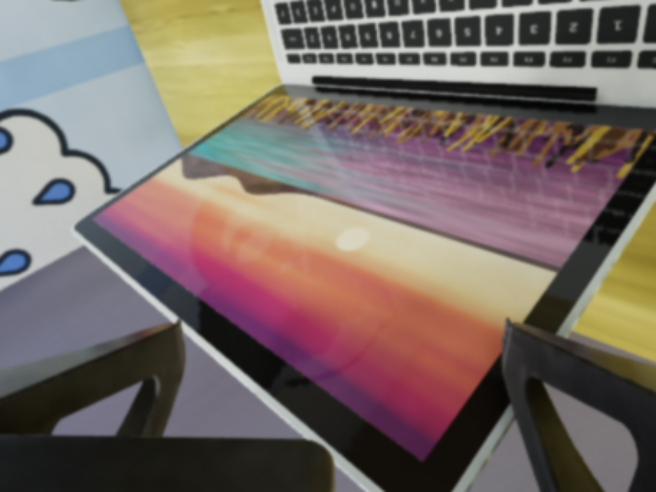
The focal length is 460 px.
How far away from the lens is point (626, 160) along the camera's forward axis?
0.18 metres

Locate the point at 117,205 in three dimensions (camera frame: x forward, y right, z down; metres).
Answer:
(0.317, -0.143, -0.028)

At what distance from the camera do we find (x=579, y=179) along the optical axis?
184mm

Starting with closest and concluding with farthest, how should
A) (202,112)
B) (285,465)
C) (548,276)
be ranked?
(285,465) → (548,276) → (202,112)

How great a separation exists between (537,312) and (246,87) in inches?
15.52

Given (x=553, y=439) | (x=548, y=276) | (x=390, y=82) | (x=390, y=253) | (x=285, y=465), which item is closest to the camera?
(x=285, y=465)

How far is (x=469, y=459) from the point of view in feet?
0.39

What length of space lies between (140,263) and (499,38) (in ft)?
0.74

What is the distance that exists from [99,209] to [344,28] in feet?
0.69

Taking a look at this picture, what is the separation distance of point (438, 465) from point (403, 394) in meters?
0.02

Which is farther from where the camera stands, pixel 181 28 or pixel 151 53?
pixel 151 53

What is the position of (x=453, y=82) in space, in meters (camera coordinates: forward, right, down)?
(0.271, 0.075, -0.097)

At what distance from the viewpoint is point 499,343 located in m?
0.14

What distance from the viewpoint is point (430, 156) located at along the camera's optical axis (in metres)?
0.23

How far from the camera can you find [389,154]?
0.25 meters

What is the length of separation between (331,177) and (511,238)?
0.355 ft

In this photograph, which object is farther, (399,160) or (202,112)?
(202,112)

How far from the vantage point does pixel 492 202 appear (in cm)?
19.1

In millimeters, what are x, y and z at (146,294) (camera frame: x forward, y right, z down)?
(226, -89, 24)

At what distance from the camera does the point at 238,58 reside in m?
0.45

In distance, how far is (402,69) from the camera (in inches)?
11.67

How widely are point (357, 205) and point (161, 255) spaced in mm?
109

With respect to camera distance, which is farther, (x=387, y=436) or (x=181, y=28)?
(x=181, y=28)
